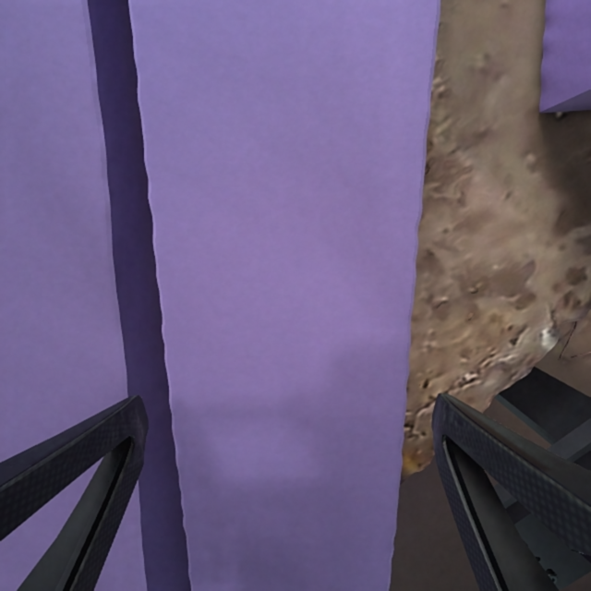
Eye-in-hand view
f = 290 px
Question: the depth at pixel (496, 127), in centimetres?
Answer: It's roughly 15.2cm from the lens.

Question: Say how far pixel (523, 97) is from pixel (461, 13). I need it in centimetres.
Answer: 5.2cm

Question: What depth does the camera see pixel (46, 198) at, in centimetres?
Answer: Its depth is about 10.2cm.

Question: For this image, is pixel (63, 203) less than 5cm away from the camera? Reply YES or NO.
Answer: NO.

Question: Distance, pixel (472, 367) to pixel (34, 391), in centimetres?
Answer: Straight line: 22.6cm.

Question: Pick the farther one: pixel (472, 367) or pixel (523, 97).
Answer: Pixel (472, 367).

Question: If I drew a straight line from pixel (63, 203) to pixel (46, 198), how long would it be, in centimetres?
Answer: Roughly 0.6cm.

Question: what depth is pixel (34, 391) at
I need it in centimetres.
Answer: 11.7cm from the camera.

